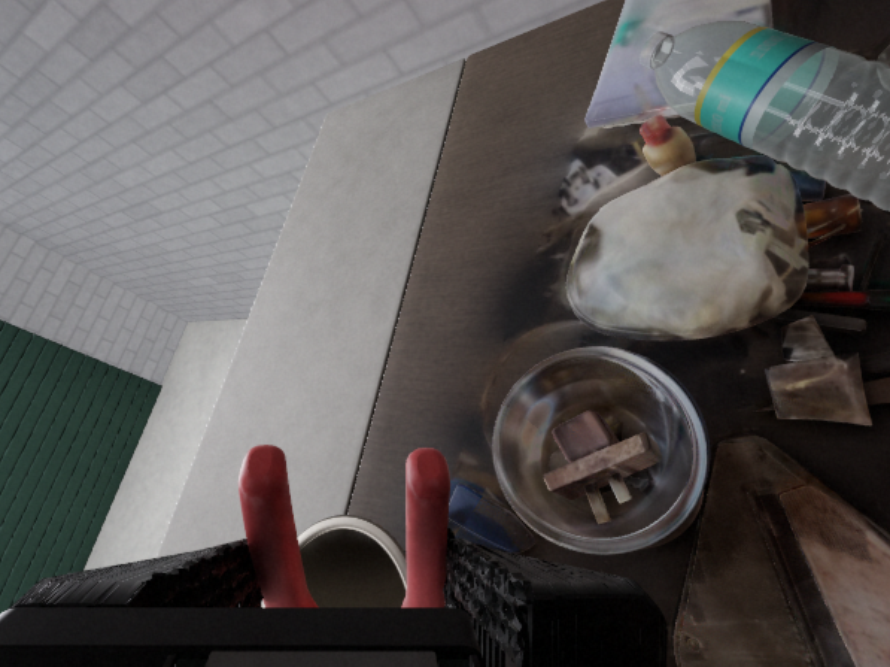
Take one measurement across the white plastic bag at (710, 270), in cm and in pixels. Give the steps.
Real size ≈ 13.1 cm
Edge pixels: (664, 176), (739, 330)
Size in pixels = √((739 - 664)² + (330 - 176)²) = 171 px
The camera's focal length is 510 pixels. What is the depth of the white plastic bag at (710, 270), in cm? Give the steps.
Distance = focal length × real size / size in pixels = 510 × 13.1 / 171 = 39.1 cm
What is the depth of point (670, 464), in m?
0.367
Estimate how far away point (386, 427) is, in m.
0.579
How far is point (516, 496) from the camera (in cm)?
35.6
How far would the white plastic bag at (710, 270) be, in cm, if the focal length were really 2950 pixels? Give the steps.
Distance = focal length × real size / size in pixels = 2950 × 13.1 / 171 = 226.0 cm
